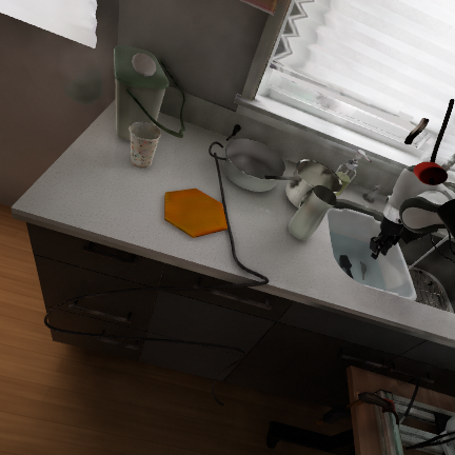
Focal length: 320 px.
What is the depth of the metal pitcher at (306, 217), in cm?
96.5
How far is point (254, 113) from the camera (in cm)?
116.9
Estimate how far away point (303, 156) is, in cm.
126.9
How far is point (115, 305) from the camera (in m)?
1.041
